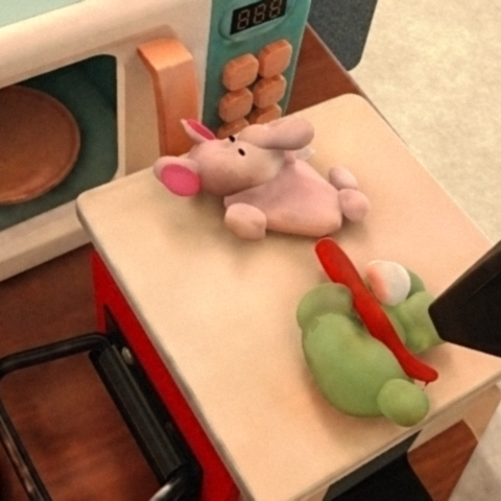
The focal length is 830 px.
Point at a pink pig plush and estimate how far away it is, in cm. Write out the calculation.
Location: (261, 182)
Edges: (159, 181), (354, 178)
Apparent size = √((354 − 159)² + (181 − 178)²) = 195 px
Actual size ≈ 8.1 cm
Distance = focal length × actual size ÷ apparent size = 830 × 8.1 ÷ 195 = 34.5 cm
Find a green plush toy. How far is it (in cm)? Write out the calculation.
Location: (357, 378)
Edges: (347, 415), (389, 262)
Apparent size = √((389 − 347)² + (415 − 262)²) = 159 px
Actual size ≈ 5.8 cm
Distance = focal length × actual size ÷ apparent size = 830 × 5.8 ÷ 159 = 30.3 cm
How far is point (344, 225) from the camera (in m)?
0.347
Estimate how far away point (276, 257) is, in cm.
33.2
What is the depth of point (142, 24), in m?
0.340
